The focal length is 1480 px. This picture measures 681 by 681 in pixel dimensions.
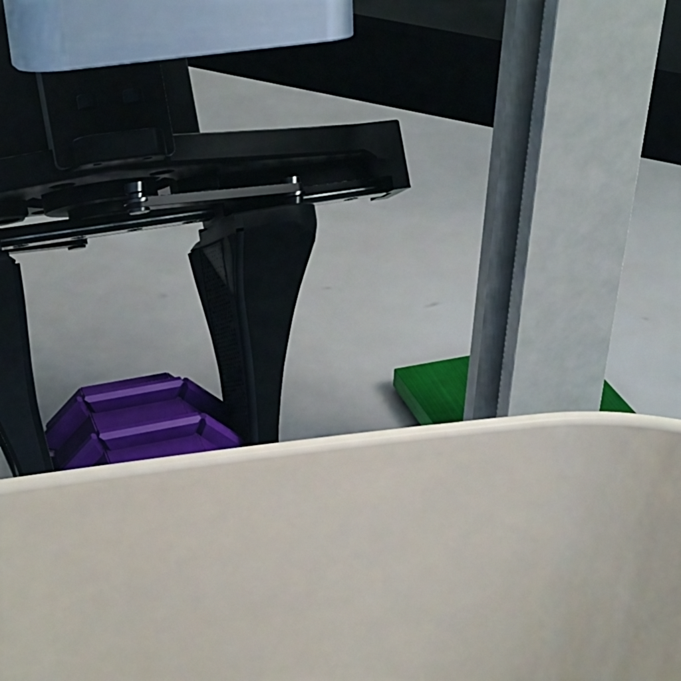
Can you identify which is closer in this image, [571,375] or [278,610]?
[278,610]

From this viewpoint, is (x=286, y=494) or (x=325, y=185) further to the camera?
(x=325, y=185)

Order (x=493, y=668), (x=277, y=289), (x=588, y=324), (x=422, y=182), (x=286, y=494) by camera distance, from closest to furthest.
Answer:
1. (x=286, y=494)
2. (x=493, y=668)
3. (x=277, y=289)
4. (x=588, y=324)
5. (x=422, y=182)

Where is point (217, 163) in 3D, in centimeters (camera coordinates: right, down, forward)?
(-3.1, -4.4, 37.2)

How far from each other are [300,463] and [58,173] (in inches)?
6.22

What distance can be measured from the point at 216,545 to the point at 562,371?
0.206 metres

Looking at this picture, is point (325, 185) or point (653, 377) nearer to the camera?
point (325, 185)

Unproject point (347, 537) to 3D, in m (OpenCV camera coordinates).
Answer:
(0.001, 0.030, 0.228)

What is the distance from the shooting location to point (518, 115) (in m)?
0.384

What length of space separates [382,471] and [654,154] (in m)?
0.685

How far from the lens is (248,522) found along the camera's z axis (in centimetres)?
22.3

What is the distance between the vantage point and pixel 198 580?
0.739ft

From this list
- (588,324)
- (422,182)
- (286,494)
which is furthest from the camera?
(422,182)

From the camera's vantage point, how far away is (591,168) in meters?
0.378

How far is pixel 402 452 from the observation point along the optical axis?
8.81 inches

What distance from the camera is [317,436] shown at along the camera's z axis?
471 mm

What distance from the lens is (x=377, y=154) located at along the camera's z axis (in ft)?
1.314

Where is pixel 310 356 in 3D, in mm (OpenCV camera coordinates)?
(-10, 6, 511)

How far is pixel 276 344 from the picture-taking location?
1.253ft

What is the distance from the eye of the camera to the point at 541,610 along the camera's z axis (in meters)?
0.244

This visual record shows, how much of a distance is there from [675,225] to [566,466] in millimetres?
392

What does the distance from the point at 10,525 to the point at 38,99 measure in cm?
17.2

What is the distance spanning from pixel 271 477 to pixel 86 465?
16.1 centimetres
